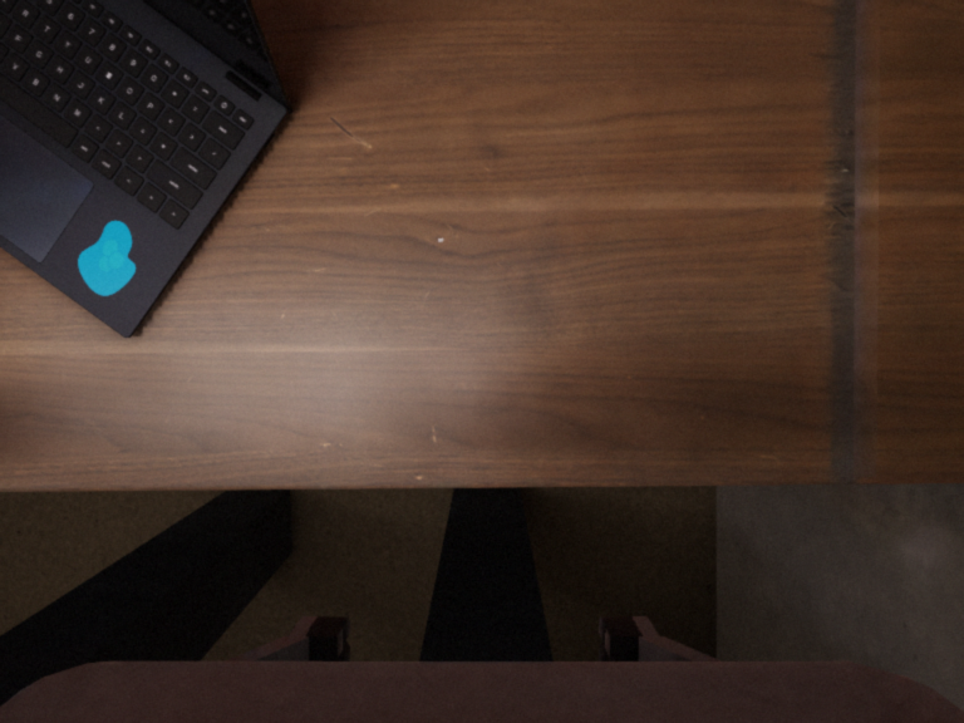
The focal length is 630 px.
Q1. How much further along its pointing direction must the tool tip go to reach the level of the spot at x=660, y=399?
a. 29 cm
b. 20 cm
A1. a

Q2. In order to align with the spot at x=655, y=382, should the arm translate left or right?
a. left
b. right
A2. b

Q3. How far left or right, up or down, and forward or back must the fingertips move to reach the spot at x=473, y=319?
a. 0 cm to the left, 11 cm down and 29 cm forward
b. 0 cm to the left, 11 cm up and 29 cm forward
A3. b

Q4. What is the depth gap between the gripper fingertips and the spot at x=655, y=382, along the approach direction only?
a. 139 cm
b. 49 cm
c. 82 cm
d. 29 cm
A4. d

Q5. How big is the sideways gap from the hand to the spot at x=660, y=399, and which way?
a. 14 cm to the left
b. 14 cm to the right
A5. b

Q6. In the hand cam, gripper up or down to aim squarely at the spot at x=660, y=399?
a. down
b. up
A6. b

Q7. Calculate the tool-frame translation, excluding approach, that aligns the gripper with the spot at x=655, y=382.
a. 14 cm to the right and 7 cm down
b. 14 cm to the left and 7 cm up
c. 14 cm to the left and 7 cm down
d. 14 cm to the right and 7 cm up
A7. d

